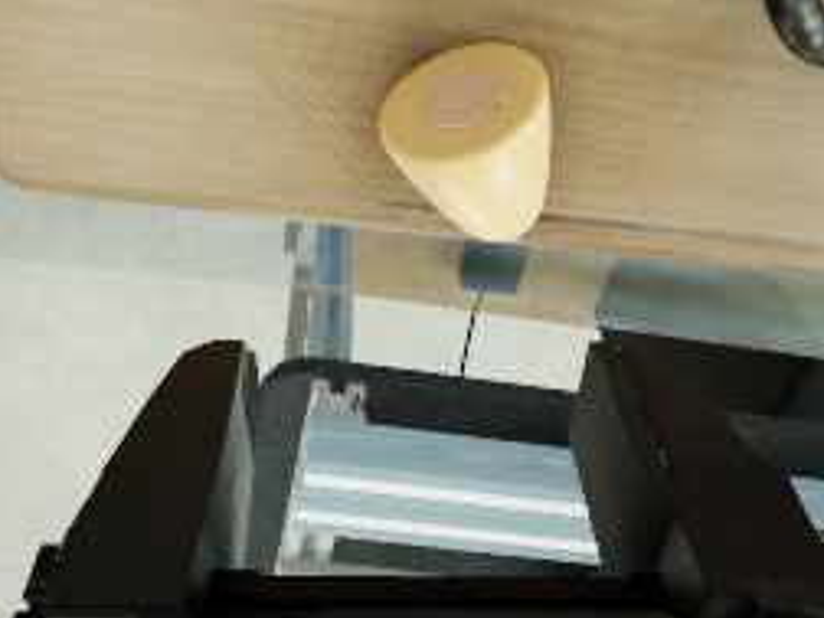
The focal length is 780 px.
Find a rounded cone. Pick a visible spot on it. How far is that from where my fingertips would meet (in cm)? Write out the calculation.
Where the fingertips would meet: pixel (419, 386), depth: about 12.8 cm
Rounded cone: pixel (479, 116), depth: about 15.8 cm
Ahead = object depth - fingertip depth = 15.8 - 12.8 = 3.0 cm
Right of the fingertips: about 1.4 cm
Down from the fingertips: about -4.9 cm
Straight-line distance = sqrt(ahead^2 + right^2 + down^2) = sqrt(3.0^2 + 1.4^2 + (-4.9)^2) = 5.9 cm
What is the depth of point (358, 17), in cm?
17.5
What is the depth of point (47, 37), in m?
0.177
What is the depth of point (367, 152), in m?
0.194
